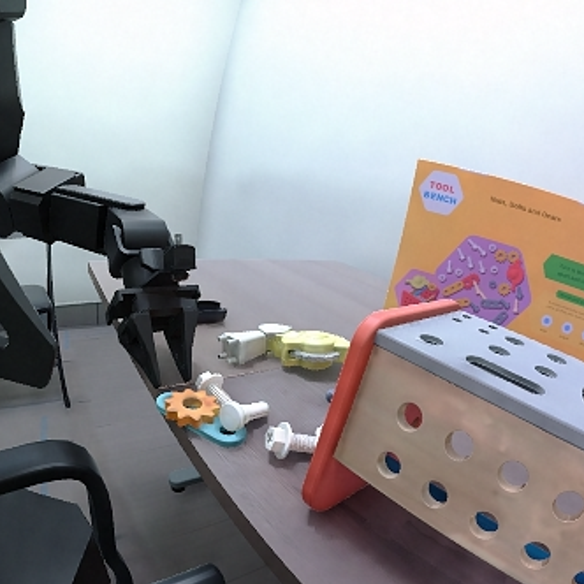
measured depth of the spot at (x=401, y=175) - 1119 mm
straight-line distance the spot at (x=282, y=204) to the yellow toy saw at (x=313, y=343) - 1221 mm
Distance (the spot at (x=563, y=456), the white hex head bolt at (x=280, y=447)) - 229 mm
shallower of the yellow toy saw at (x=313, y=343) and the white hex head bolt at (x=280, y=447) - the white hex head bolt
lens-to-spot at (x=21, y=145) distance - 1652 mm
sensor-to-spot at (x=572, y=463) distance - 142 mm
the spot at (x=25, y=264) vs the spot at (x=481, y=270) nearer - the spot at (x=481, y=270)
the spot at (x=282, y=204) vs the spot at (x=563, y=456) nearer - the spot at (x=563, y=456)
